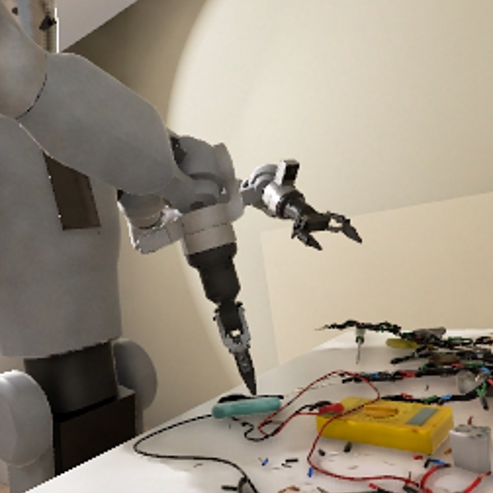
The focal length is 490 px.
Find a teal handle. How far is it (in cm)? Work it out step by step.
Position in the image: (237, 407)
Endpoints: (211, 411), (281, 403)
Size in pixels = √((281 - 211)² + (411 - 403)²) = 70 px
Real size ≈ 9.4 cm
Distance from the camera = focal length × real size / size in pixels = 490 × 9.4 / 70 = 65.8 cm
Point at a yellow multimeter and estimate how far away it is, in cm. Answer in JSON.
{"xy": [402, 421], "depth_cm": 50.8}
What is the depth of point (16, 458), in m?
0.71
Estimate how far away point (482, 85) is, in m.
1.81
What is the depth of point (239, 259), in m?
2.63
